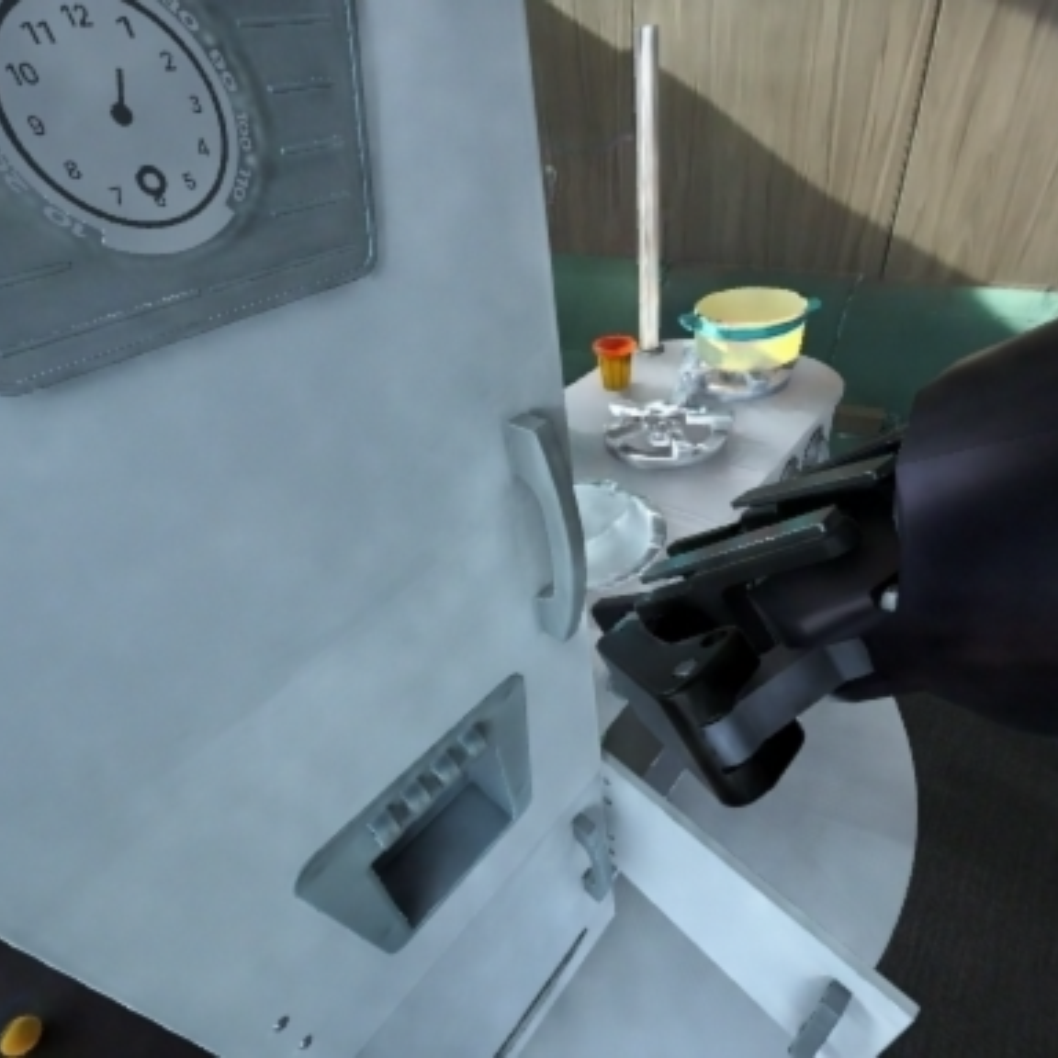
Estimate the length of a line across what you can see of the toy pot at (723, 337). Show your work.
Physical span ≈ 12.1 cm
Edges: (689, 329), (801, 329)
Apparent span = 801 − 689 = 112 px
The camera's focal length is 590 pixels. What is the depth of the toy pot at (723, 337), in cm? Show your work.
Depth = focal length × physical span ÷ apparent span = 590 × 12.1 ÷ 112 = 63.7 cm
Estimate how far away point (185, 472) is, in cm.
15.8
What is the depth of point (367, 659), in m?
0.23
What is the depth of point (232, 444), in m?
0.16
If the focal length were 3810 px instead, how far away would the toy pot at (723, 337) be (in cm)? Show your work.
Depth = focal length × physical span ÷ apparent span = 3810 × 12.1 ÷ 112 = 411.6 cm
